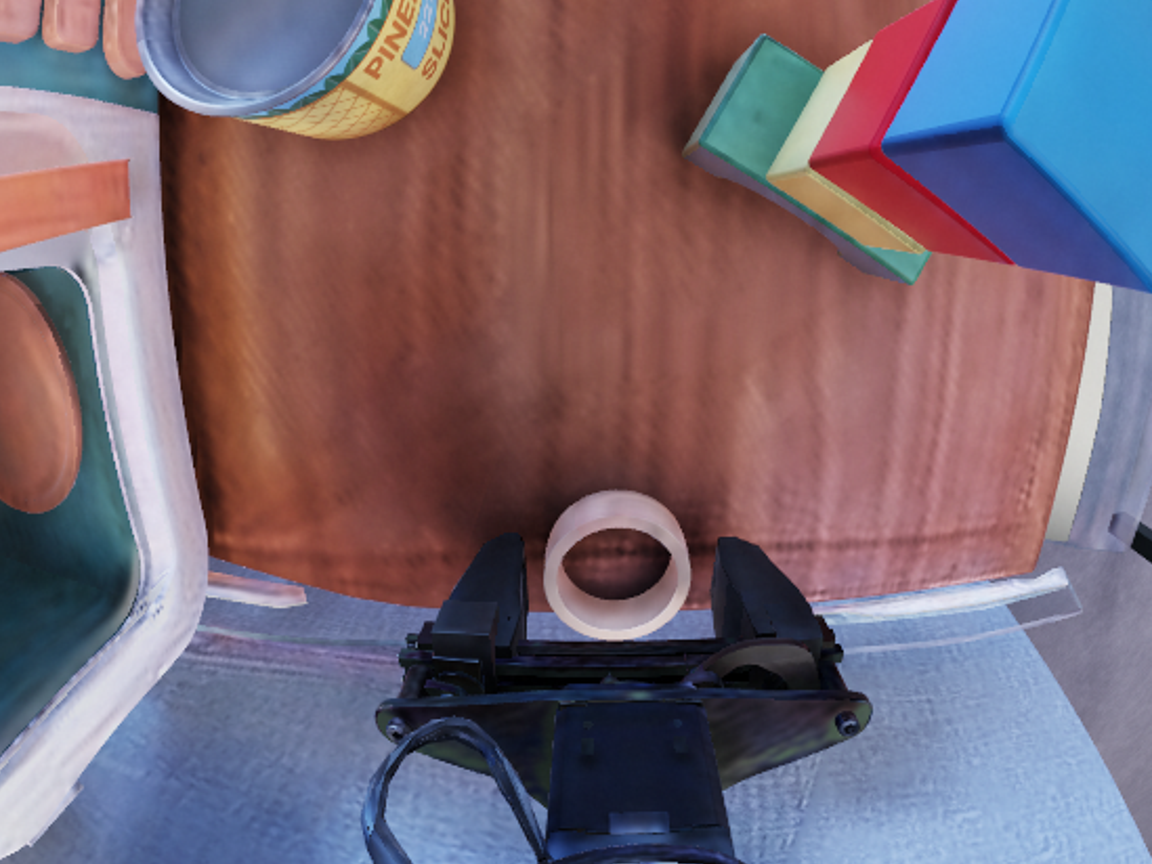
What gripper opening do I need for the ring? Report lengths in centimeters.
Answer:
About 4.0cm, judging by the image.
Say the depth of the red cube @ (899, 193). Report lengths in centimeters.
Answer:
I'd say 8.5cm.
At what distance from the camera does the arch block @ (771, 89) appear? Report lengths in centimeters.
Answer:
12.8cm.
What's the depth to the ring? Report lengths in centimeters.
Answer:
It's 17.9cm away.
